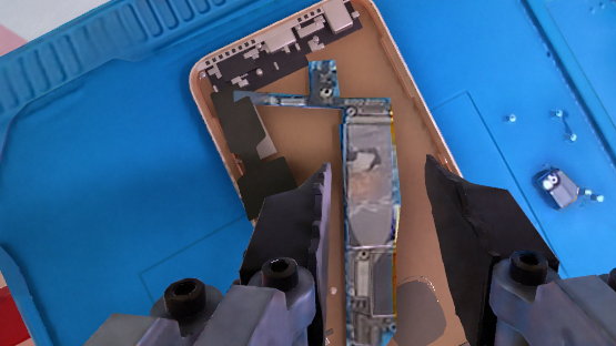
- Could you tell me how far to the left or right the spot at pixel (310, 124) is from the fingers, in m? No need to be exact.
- Left by 0.02 m
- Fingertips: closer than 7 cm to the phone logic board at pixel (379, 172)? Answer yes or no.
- Yes
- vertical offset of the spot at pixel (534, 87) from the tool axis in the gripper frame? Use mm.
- Up by 12 mm
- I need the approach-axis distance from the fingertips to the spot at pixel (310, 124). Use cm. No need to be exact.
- Approx. 4 cm
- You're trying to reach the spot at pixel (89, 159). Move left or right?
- Left
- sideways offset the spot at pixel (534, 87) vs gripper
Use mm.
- Right by 62 mm
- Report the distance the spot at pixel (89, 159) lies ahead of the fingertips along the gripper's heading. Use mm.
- Approx. 38 mm
